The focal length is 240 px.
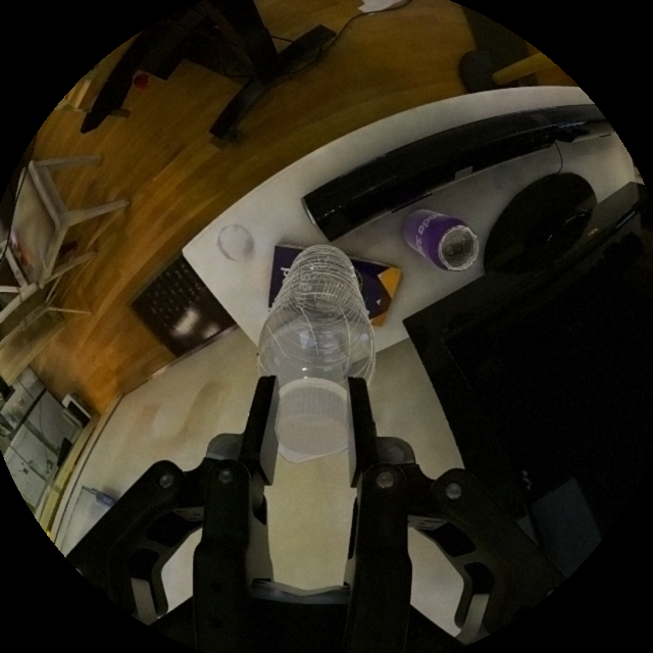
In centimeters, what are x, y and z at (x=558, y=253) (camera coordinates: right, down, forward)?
(36.1, -11.4, 23.7)

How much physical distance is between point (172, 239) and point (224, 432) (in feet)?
3.021

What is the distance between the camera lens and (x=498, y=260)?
1.132 ft

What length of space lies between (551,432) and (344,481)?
1.015ft

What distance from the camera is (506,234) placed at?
0.318 metres

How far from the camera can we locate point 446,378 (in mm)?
241

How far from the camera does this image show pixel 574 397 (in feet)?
0.426

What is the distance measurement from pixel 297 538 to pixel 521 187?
70.5 cm

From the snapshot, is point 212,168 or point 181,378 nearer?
point 212,168

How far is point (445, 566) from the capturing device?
0.160m

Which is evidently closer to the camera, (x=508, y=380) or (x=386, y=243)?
(x=508, y=380)

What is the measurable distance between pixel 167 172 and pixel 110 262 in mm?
662

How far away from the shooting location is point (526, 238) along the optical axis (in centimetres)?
31.5

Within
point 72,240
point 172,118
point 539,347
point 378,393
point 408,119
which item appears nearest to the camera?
point 539,347

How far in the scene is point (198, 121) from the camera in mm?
653

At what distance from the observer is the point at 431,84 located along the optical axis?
566 mm

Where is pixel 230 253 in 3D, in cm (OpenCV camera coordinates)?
(-15.5, -11.7, 35.2)

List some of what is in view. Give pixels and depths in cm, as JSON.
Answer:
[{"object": "clear plastic water bottle", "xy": [298, 350], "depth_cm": 9.5}, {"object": "chair", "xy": [90, 212], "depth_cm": 56.6}, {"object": "purple soda can", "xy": [440, 244], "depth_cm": 22.7}, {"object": "black soundbar", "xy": [416, 182], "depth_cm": 22.9}]
